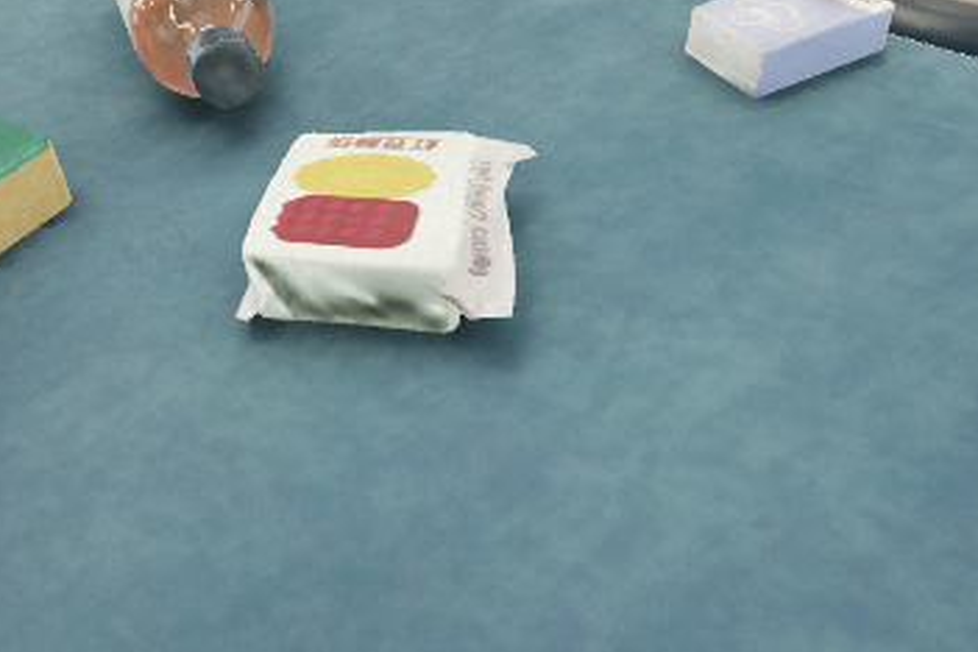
Width of the white snack packet at x=338, y=224 please. (Unit: millimeters) 88
